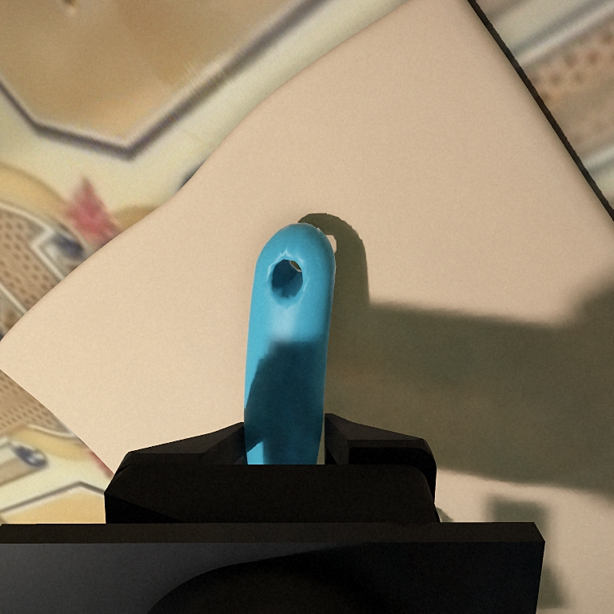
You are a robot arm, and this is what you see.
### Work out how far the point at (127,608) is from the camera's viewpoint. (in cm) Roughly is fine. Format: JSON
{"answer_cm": 12}

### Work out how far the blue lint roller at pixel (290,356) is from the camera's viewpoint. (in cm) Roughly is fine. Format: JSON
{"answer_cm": 19}

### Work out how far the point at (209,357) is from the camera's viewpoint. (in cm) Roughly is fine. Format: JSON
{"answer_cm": 25}

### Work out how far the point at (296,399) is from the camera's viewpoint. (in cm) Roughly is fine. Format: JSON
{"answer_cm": 19}

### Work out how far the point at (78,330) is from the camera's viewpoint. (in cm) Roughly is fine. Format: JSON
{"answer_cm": 27}

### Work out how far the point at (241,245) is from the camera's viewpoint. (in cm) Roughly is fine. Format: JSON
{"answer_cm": 21}

